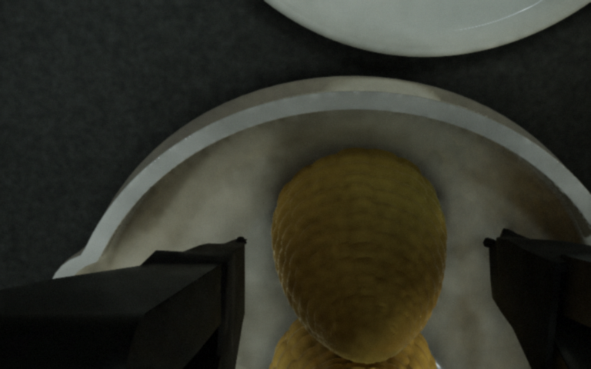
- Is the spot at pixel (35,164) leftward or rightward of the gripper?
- left
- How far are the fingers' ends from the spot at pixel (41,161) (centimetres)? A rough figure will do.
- 7 cm
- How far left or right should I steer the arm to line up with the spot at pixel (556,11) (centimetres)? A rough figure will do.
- right by 4 cm
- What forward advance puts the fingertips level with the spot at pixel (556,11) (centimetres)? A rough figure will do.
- 1 cm
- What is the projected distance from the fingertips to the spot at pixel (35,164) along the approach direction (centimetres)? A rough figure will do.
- 2 cm
